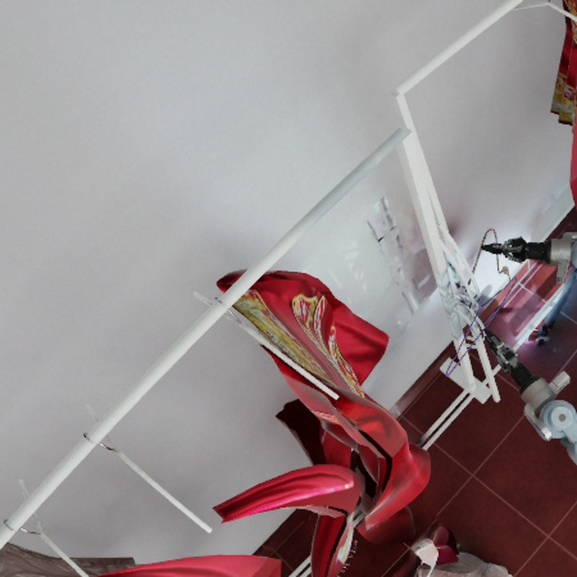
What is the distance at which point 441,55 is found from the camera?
4.008 feet

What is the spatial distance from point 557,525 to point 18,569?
1.924 meters

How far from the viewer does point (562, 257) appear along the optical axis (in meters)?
1.586

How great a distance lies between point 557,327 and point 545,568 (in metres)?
1.034

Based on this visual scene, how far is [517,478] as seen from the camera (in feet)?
7.670

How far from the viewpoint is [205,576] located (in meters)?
1.427

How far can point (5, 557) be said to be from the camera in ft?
4.051

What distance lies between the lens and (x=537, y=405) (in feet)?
4.704

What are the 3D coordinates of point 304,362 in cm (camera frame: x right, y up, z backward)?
(3.0, -14.0, -120.9)

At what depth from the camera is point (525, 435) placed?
240.7 cm

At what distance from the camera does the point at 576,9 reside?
1.534 metres

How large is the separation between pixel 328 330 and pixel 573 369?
138.3 cm

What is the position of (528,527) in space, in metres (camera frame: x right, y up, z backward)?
(0.911, -0.947, -2.232)

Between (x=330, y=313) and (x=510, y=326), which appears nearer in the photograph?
(x=330, y=313)

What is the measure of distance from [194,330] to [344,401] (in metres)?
0.303
